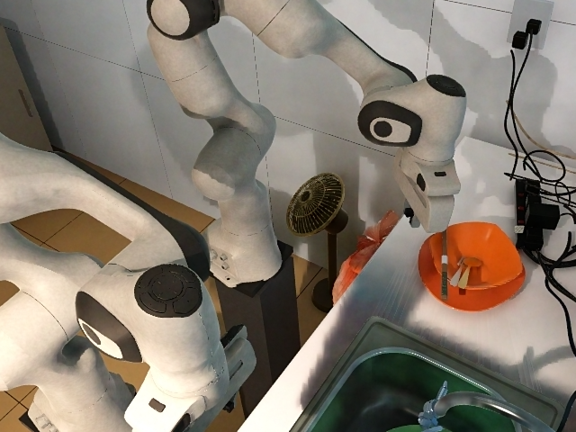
Q1. Checking: how far is the point at (317,146) from my camera right now? In m, please.
A1. approximately 2.18 m

Q2. What's the difference between how far the floor fan at (319,206) is and how far the brown chopsticks at (445,295) is from the camera? In m, please.
A2. approximately 0.84 m

Q3. Which object, the point at (58,184) or the point at (551,348), has more distance to the camera?
A3. the point at (551,348)

